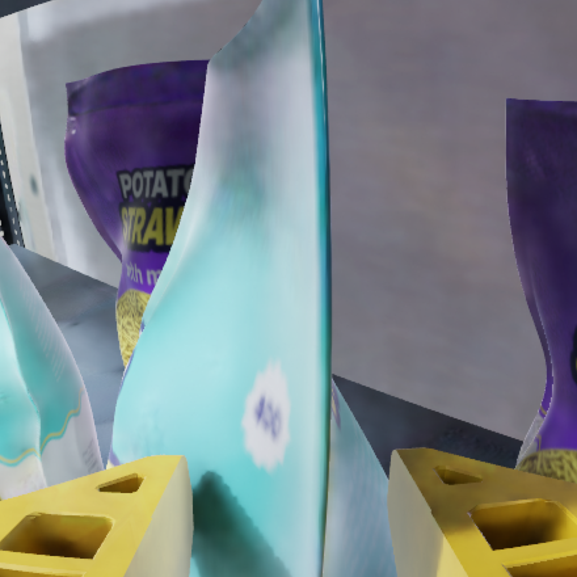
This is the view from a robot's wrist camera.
Does the surface at column 197, row 463 lie farther from the camera than the teal snack bag located at column 1, row 430?
no

Does the surface at column 0, row 346 lie farther from the camera than the surface at column 295, row 342?
yes

Does the surface at column 211, row 273 lie farther from the camera than the surface at column 449, row 476?
yes

Does the surface at column 281, row 12 lie farther from the camera than the surface at column 42, row 358?
no

